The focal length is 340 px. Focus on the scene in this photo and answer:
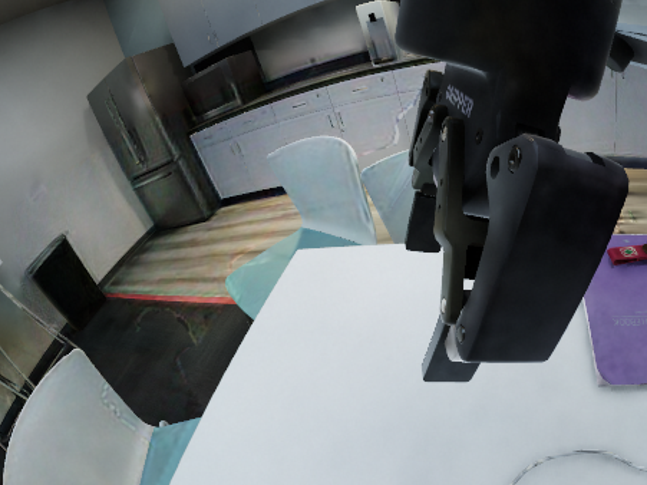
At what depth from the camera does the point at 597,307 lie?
0.31 metres

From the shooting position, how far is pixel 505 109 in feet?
0.25

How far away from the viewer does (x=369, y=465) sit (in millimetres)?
290

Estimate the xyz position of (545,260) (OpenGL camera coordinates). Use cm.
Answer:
(4.7, -0.3, -6.1)

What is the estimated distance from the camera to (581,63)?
0.215 feet

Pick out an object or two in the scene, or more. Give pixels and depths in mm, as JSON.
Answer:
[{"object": "small red key fob", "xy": [624, 256], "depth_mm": 338}]

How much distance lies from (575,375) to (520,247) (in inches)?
13.42

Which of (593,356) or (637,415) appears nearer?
(637,415)

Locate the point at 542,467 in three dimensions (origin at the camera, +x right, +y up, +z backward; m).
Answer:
(0.196, -0.205, -0.217)

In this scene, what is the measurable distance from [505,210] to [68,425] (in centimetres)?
92.1

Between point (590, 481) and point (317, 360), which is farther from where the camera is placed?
point (317, 360)

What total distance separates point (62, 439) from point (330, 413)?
0.69m

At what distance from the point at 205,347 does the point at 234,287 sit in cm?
77.5

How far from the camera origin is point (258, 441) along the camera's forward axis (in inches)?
14.06

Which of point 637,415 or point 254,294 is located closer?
point 637,415

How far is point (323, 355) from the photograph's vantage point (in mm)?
434

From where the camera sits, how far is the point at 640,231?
3.941 feet

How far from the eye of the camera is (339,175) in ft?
3.48
